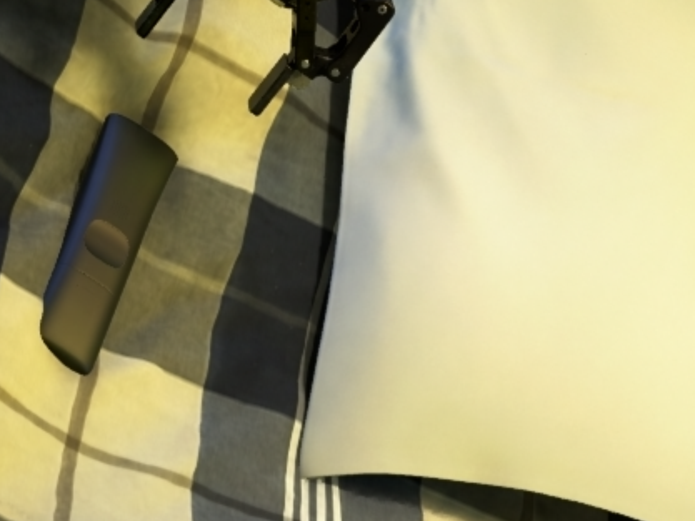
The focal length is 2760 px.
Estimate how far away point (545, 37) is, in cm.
185.0
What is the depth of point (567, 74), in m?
1.837
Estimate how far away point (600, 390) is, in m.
1.726
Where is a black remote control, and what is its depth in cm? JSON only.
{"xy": [114, 188], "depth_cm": 166.4}
